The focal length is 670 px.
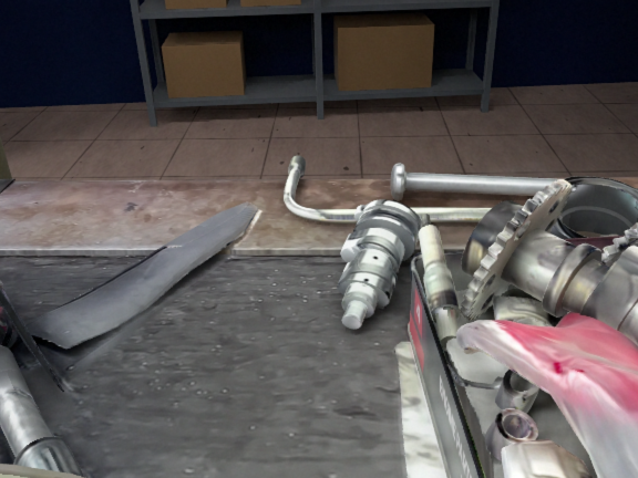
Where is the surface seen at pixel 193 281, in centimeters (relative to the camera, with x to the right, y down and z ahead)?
(-7.1, 2.4, 37.8)

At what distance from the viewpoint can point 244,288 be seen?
1.217 ft

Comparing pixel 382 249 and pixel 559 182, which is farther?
pixel 382 249

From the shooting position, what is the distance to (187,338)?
1.095 ft

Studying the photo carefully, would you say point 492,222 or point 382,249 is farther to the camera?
point 382,249

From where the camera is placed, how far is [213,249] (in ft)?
1.298

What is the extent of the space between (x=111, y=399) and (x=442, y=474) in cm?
14.7

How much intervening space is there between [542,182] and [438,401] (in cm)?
22.7

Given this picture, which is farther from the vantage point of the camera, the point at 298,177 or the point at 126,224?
the point at 298,177

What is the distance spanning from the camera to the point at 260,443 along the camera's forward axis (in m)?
0.273

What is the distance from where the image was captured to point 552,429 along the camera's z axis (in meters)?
0.235

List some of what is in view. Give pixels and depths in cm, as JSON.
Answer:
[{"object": "silver camshaft", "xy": [379, 251], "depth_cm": 35.4}, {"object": "grey strip", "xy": [161, 277], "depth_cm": 37.7}]

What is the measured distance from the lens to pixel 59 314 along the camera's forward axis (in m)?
0.345

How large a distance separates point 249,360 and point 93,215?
18.9 centimetres

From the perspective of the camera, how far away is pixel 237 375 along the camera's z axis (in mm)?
309

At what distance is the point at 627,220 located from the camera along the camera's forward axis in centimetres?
36.9

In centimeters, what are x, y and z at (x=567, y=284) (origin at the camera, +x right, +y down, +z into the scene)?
(9.6, 1.8, 25.7)

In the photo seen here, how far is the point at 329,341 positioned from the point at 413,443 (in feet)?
0.249
